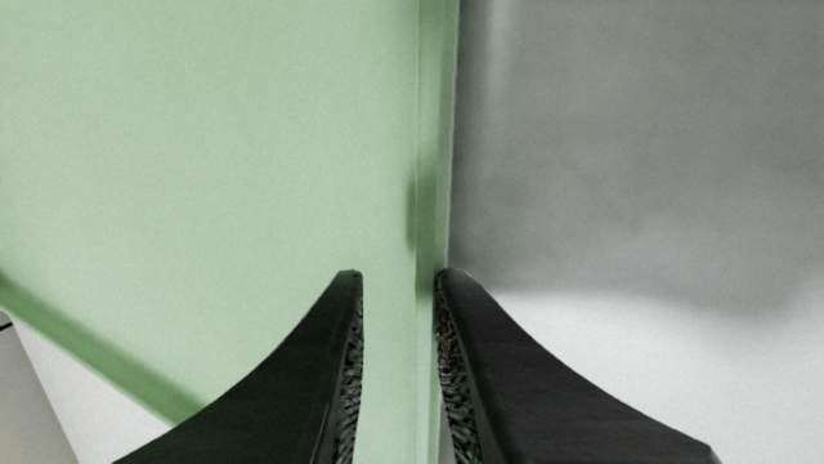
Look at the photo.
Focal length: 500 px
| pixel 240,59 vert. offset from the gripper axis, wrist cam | 4.7 cm up |
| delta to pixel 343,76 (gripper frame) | 1.3 cm left, 4.6 cm up, 3.0 cm forward |
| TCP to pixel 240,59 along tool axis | 5.1 cm |
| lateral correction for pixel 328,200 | 2.0 cm left |
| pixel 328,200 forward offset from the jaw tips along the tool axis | 3.4 cm |
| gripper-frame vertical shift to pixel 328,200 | 1.1 cm up |
